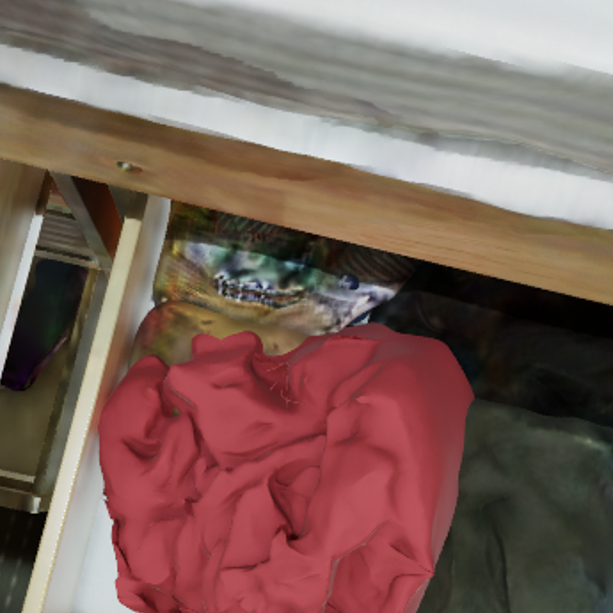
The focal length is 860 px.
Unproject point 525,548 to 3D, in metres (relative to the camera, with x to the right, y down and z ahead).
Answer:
(0.144, 0.160, 0.569)

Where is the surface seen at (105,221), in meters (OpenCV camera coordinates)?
(-0.214, -0.091, 0.910)

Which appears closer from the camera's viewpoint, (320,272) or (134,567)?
(134,567)

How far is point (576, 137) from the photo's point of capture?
304 mm

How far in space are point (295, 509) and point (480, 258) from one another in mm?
214

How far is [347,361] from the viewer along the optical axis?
614 mm

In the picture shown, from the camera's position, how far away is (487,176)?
353 millimetres

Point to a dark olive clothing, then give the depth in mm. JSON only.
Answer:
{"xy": [537, 491], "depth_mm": 605}

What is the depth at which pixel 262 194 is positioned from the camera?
16.98 inches

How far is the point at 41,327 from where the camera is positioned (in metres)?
1.18

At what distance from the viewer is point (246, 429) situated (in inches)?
23.35

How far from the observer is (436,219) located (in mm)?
412

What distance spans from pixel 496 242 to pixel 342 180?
89 millimetres

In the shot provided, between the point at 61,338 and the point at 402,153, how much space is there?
92.3 cm

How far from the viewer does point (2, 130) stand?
42.3cm

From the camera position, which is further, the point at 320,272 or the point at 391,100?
the point at 320,272

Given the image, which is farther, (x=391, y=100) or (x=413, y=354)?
(x=413, y=354)

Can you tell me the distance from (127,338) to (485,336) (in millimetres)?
271
